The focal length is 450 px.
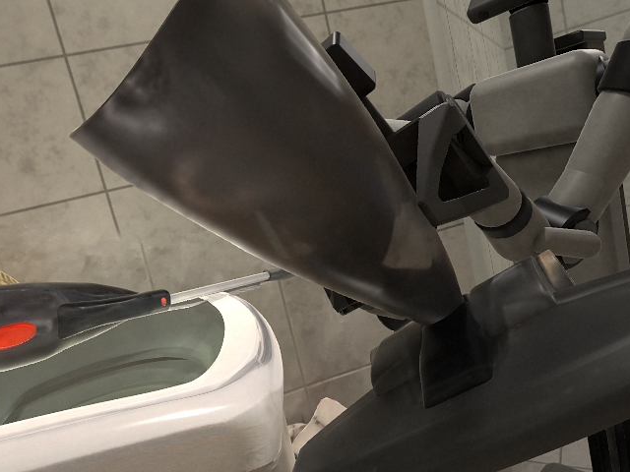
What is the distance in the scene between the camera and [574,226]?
0.573 meters

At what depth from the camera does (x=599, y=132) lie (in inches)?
22.67

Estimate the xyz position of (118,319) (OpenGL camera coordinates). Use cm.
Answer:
(-28.7, -12.2, -66.1)

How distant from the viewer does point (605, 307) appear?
0.195 meters

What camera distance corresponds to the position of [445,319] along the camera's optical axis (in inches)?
10.23

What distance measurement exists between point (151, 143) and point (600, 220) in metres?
0.766

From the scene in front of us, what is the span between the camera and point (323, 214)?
18.3 cm

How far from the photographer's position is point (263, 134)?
157 mm

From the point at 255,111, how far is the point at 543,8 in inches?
30.05

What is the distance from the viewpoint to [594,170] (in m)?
0.578

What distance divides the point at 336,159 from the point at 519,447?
0.132m

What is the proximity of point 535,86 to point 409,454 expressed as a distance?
67.3 centimetres

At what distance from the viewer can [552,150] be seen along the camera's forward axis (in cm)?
74.6

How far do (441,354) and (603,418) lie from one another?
79 millimetres

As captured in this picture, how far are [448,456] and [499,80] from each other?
706 millimetres

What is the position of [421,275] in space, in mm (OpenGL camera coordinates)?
(54, -20, -232)

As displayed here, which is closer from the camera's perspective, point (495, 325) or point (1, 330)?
point (495, 325)

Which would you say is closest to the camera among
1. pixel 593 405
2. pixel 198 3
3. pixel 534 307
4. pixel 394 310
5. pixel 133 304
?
pixel 198 3

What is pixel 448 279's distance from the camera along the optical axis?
0.249 metres

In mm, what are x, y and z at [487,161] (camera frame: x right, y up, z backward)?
(100, 43, -264)

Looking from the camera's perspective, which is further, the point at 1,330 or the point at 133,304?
the point at 133,304

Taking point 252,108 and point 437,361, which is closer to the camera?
point 252,108

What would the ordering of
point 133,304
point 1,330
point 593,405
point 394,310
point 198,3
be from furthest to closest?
point 133,304 → point 1,330 → point 394,310 → point 593,405 → point 198,3
